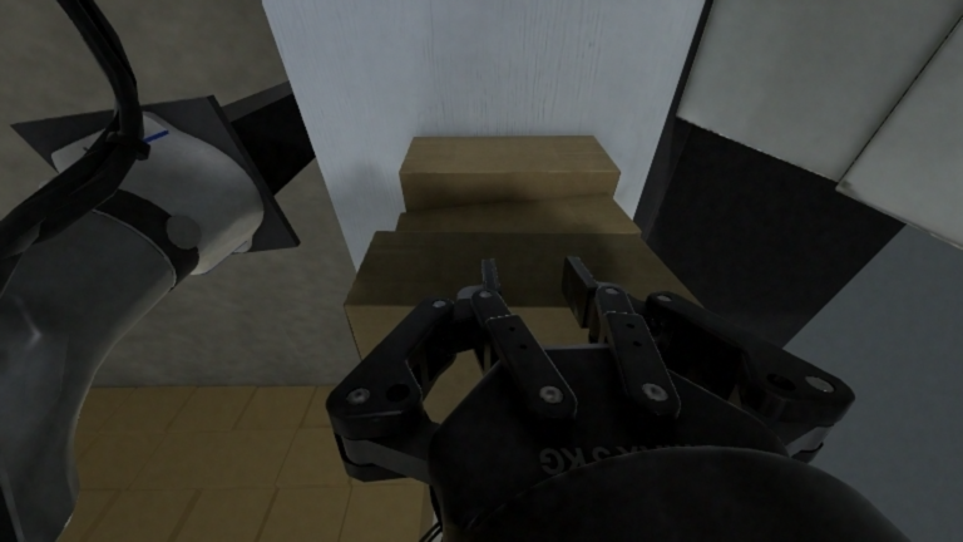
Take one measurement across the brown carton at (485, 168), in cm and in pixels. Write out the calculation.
Actual span ≈ 21.8 cm
Edges: (399, 175), (611, 160)
Apparent span = sqrt((611 - 399)^2 + (175 - 160)^2) = 213 px
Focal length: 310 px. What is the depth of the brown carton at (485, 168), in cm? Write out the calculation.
Distance = focal length * actual span / apparent span = 310 * 21.8 / 213 = 31.7 cm
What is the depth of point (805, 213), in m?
0.470
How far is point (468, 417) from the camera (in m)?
0.077
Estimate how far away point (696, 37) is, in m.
0.325
